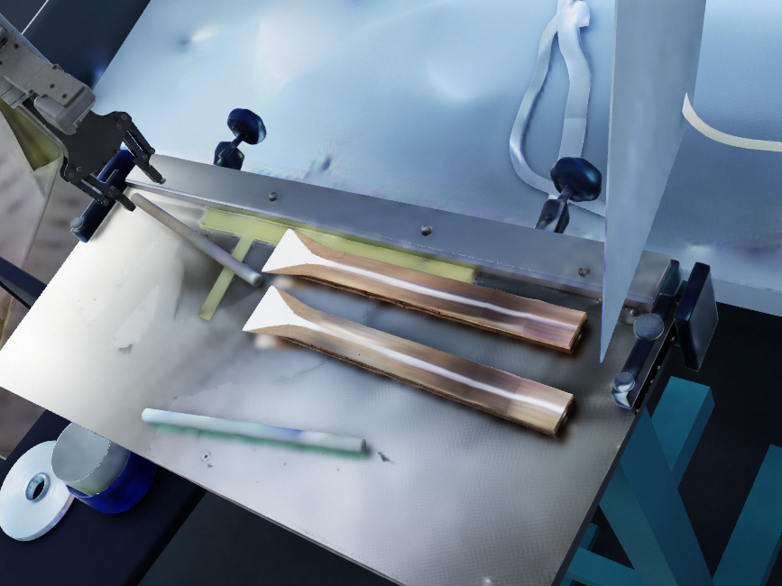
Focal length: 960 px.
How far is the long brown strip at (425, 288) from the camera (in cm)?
83.4
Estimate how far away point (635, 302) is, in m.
0.724
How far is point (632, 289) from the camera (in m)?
0.728
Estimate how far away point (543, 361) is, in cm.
74.2
